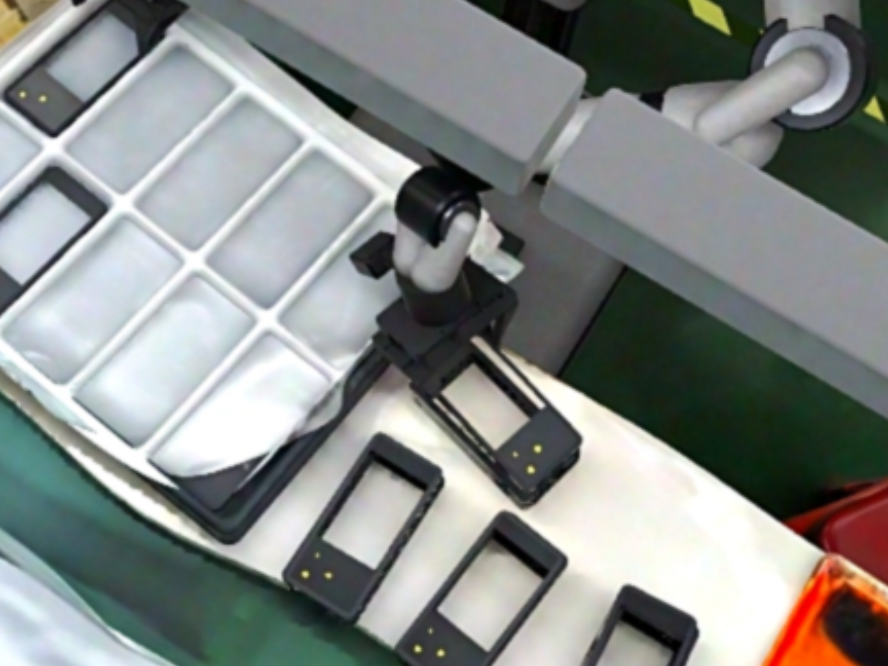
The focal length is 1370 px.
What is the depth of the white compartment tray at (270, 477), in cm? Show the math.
Physical size: about 36.8 cm
Edges: (35, 378), (273, 99)
Apparent size = sqrt((273 - 35)^2 + (378 - 99)^2) = 367 px
Distance = focal length * physical size / apparent size = 1370 * 36.8 / 367 = 137.4 cm
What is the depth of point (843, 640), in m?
1.306
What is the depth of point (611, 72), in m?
2.358
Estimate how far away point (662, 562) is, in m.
1.319
